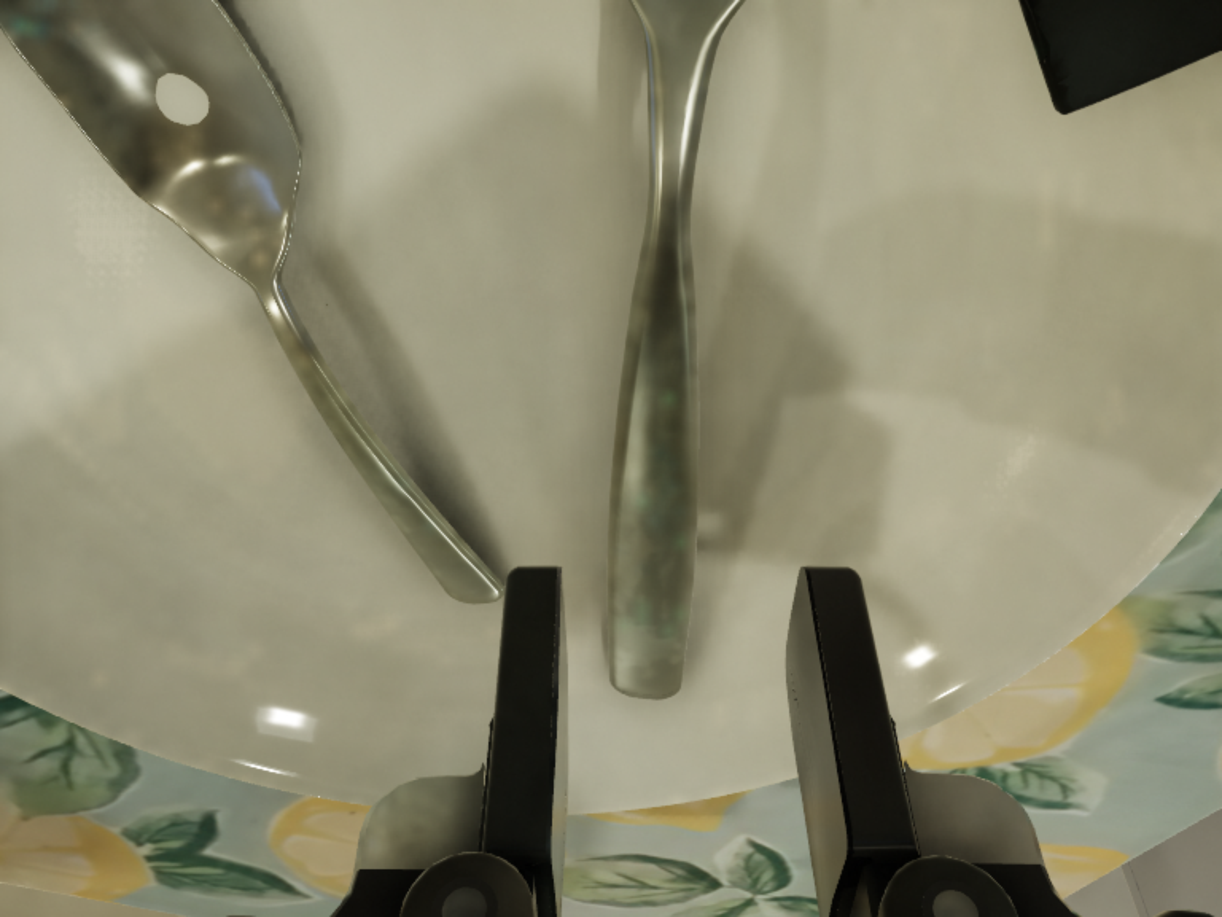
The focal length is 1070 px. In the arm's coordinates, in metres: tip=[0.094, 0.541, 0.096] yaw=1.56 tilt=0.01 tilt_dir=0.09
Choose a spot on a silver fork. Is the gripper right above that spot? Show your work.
Silver fork: at (653, 596)
Where the gripper would land: (671, 477)
Gap right in the picture ≈ -0.002 m
Gap up in the picture ≈ -0.035 m
Picture right, in the arm's axes = (cos(yaw), sin(yaw)) = (cos(1.56), sin(1.56)) = (0.011, 1.000)
Picture up, in the arm's axes = (-sin(yaw), cos(yaw)) = (-1.000, 0.011)
Move = gap right * picture right + gap up * picture up = -0.002 * (0.011, 1.000) + (-0.035) * (-1.000, 0.011) = (0.035, -0.002) m
Goal = tip + move = (0.094, 0.541) + (0.035, -0.002) = (0.129, 0.539) m
Distance to move = sqrt(0.035^2 + (-0.002)^2) = 0.035 m
Lined up (within 0.02 m)? 0.035 >= 0.02, so no
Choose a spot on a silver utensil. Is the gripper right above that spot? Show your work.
Silver utensil: at (217, 188)
Where the gripper would land: (671, 477)
Gap right in the picture ≈ -0.062 m
Gap up in the picture ≈ 0.034 m
Picture right, in the arm's axes = (cos(yaw), sin(yaw)) = (cos(1.56), sin(1.56)) = (0.011, 1.000)
Picture up, in the arm's axes = (-sin(yaw), cos(yaw)) = (-1.000, 0.011)
Move = gap right * picture right + gap up * picture up = -0.062 * (0.011, 1.000) + 0.034 * (-1.000, 0.011) = (-0.035, -0.062) m
Goal = tip + move = (0.094, 0.541) + (-0.035, -0.062) = (0.059, 0.479) m
Distance to move = sqrt((-0.035)^2 + (-0.062)^2) = 0.071 m
Lined up (within 0.02 m)? 0.071 >= 0.02, so no
